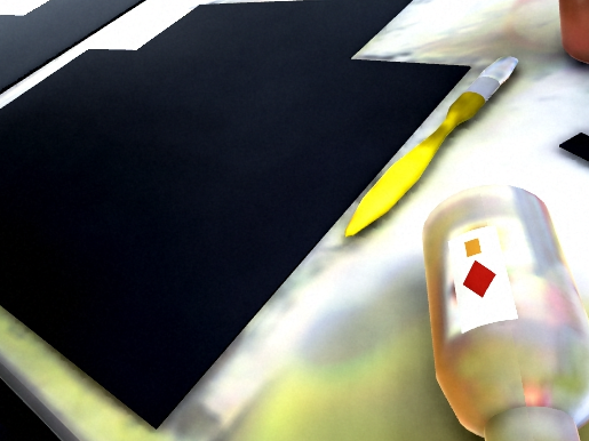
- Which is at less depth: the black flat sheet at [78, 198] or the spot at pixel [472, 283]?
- The spot at pixel [472, 283]
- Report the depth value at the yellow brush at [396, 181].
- Approx. 37.0 cm
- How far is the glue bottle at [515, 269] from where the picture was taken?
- Approx. 22.4 cm
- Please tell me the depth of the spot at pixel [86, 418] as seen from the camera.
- Approx. 31.9 cm
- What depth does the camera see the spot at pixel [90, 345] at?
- Approx. 35.9 cm
